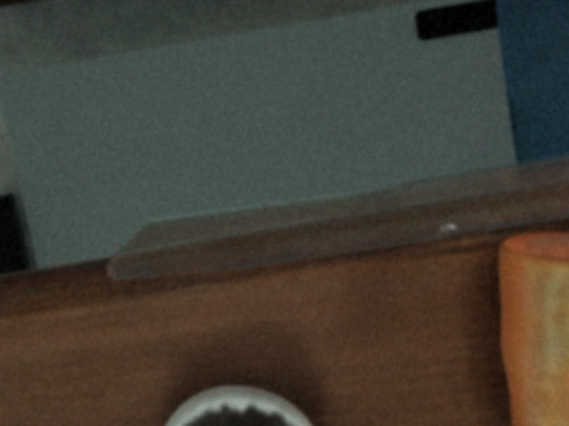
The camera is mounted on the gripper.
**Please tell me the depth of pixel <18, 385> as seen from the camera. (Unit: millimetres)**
around 252 mm

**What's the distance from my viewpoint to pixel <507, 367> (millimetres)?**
around 243 mm

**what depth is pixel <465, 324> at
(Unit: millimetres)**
around 255 mm

